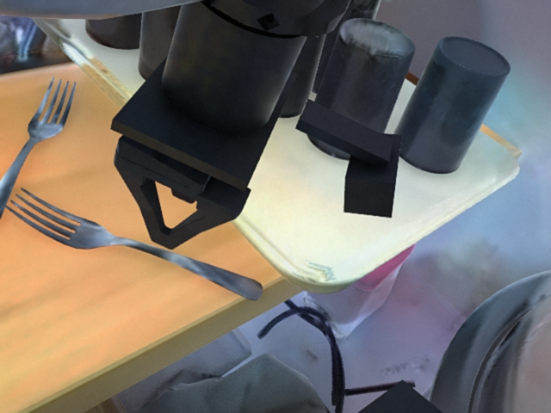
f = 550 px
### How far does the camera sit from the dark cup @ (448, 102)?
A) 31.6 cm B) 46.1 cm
B

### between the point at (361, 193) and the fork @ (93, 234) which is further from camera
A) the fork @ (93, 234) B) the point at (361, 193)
A

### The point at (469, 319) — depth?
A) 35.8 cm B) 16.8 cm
A

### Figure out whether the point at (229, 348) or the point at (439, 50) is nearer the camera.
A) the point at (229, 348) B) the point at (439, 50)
B

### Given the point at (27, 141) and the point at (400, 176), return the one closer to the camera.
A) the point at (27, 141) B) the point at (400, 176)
A

